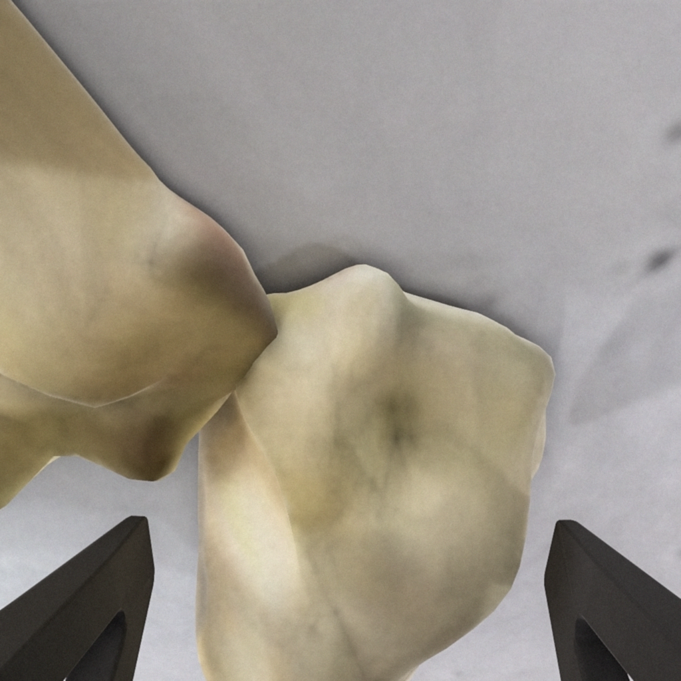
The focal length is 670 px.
Operator: Guess how far the spot at (169, 320) is from the lens.
Robot: Roughly 0.076 m from the viewpoint.
Operator: Guess how far the spot at (352, 668) is from the lens.
Robot: Roughly 0.096 m from the viewpoint.
Operator: Guess how far the spot at (69, 290) is from the lens.
Robot: Roughly 0.068 m from the viewpoint.
Operator: Guess how far the spot at (358, 499) is from the lens.
Robot: Roughly 0.085 m from the viewpoint.
Operator: Guess how far the spot at (318, 298) is from the lens.
Robot: Roughly 0.093 m from the viewpoint.
Operator: Guess how far the spot at (0, 146) is from the lens.
Robot: Roughly 0.064 m from the viewpoint.
